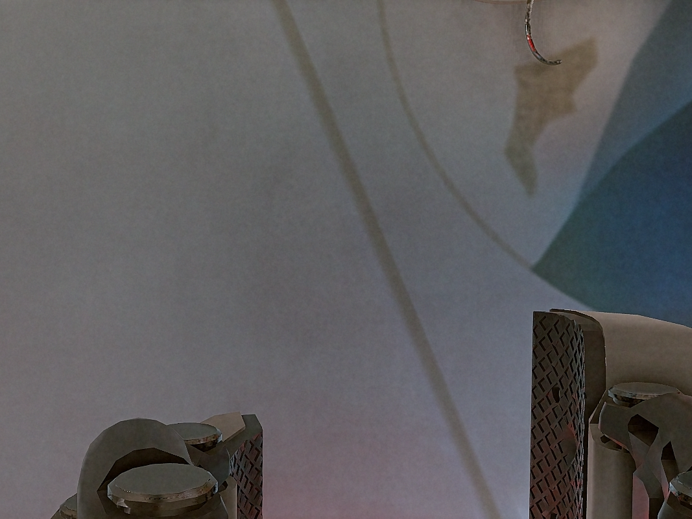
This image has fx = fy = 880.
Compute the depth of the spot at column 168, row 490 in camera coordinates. About 6.2 centimetres.
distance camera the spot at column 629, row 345 About 10.9 centimetres.
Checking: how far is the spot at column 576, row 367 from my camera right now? About 11.6 centimetres.
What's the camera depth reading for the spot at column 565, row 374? About 12.1 centimetres.
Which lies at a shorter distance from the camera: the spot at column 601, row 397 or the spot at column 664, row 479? The spot at column 664, row 479.
